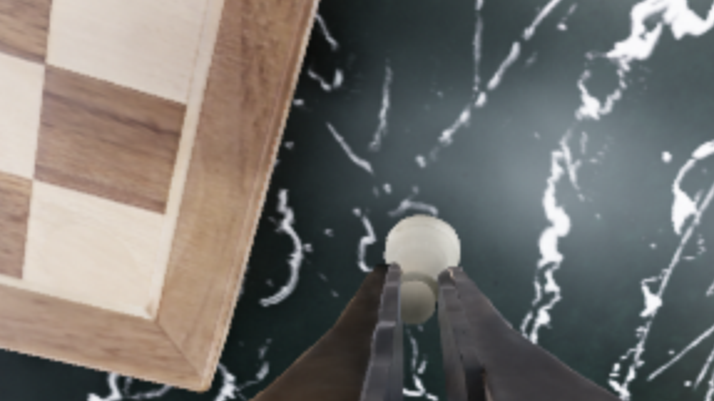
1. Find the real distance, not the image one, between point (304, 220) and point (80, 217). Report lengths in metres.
0.058m
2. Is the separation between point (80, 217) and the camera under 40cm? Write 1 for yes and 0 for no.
1
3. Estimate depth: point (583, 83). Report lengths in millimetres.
186mm
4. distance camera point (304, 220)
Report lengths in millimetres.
210mm
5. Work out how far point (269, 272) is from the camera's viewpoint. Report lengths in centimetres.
21.9cm
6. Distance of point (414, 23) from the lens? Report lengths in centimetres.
18.2cm
